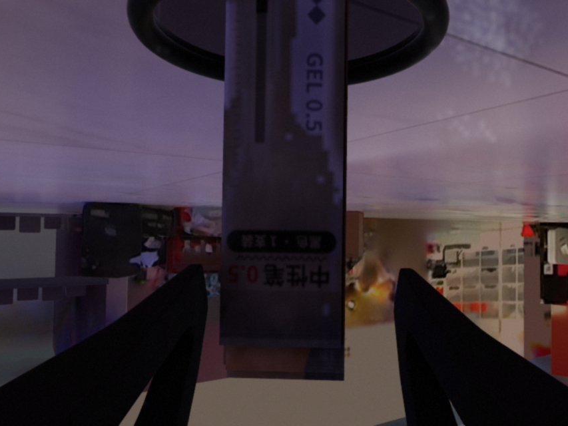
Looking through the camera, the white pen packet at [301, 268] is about 11.9 cm away.
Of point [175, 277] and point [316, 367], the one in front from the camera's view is point [175, 277].
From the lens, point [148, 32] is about 13.4 cm away.
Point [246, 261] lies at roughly 12.0 cm from the camera.
